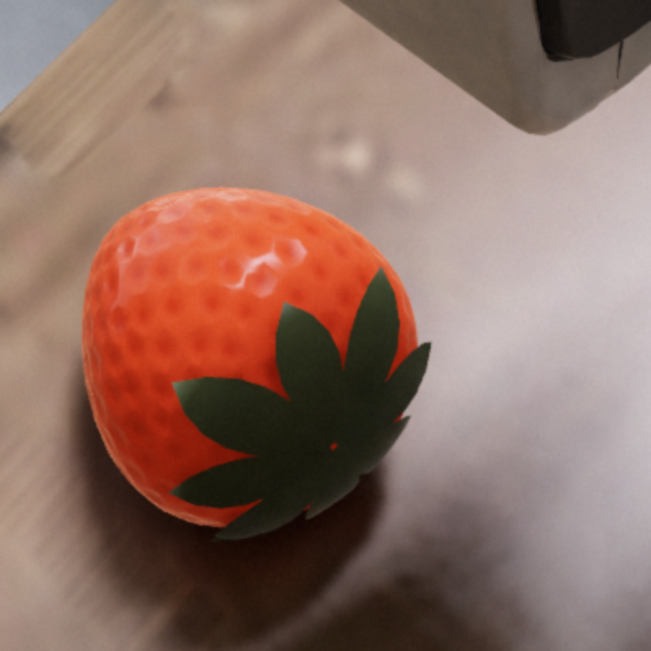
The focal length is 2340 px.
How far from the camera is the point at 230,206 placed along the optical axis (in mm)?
284

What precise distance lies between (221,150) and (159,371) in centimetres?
6.8

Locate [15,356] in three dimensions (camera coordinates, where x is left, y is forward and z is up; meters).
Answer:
(0.042, 0.316, -0.004)

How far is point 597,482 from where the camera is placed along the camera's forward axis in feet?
1.008

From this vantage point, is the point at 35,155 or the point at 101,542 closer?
the point at 101,542

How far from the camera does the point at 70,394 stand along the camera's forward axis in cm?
31.3

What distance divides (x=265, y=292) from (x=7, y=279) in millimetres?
60

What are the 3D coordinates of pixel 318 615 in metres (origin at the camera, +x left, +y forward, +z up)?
(0.001, 0.295, -0.036)

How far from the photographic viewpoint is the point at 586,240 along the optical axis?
1.080 ft

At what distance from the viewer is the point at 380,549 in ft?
0.987

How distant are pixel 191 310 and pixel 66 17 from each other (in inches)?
29.61

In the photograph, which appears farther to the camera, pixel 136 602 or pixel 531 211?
pixel 531 211

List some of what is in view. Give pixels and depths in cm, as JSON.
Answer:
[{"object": "red strawberry", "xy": [219, 356], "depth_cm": 27.4}]

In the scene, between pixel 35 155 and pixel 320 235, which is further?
pixel 35 155

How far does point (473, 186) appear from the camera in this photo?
1.096 ft

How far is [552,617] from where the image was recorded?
0.971 feet

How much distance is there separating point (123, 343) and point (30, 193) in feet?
0.192

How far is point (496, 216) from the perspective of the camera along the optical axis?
331 millimetres
